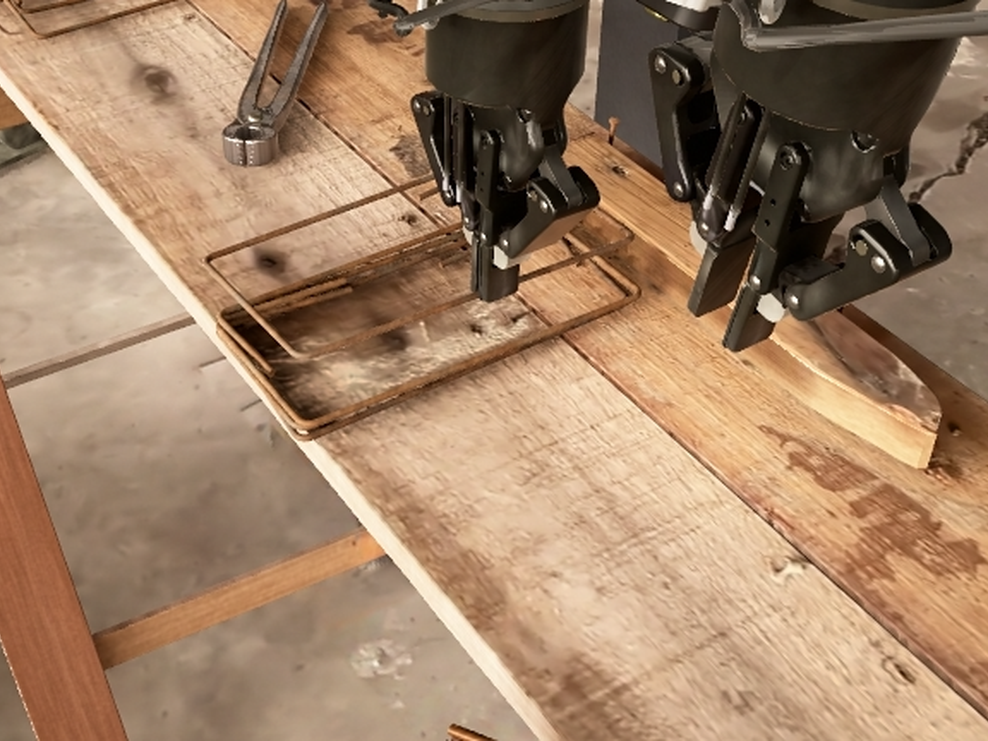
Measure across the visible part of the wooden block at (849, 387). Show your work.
Real span ≈ 5.0 cm
Edge pixels: (826, 417), (883, 345)
Span in the image = √((883 − 826)² + (417 − 345)²) = 92 px
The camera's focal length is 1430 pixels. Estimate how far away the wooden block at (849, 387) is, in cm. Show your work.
Depth = focal length × real span ÷ span in the image = 1430 × 5.0 ÷ 92 = 77.7 cm
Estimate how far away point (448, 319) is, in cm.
79.6
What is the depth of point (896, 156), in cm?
46.8
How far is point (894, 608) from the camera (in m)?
0.640
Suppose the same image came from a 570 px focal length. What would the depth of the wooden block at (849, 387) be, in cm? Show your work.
Depth = focal length × real span ÷ span in the image = 570 × 5.0 ÷ 92 = 31.0 cm
